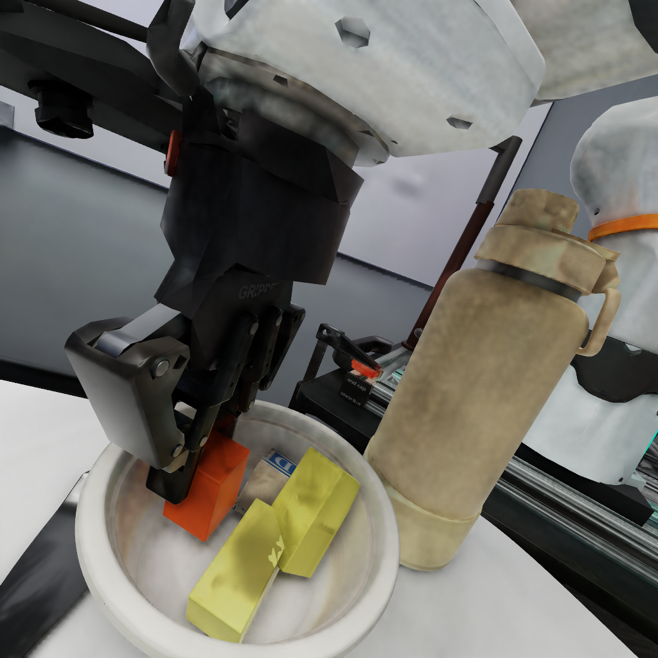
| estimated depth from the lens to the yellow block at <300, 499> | 18 cm |
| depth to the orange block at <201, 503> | 16 cm |
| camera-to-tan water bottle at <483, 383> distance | 19 cm |
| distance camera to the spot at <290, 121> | 10 cm |
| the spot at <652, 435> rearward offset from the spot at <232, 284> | 21 cm |
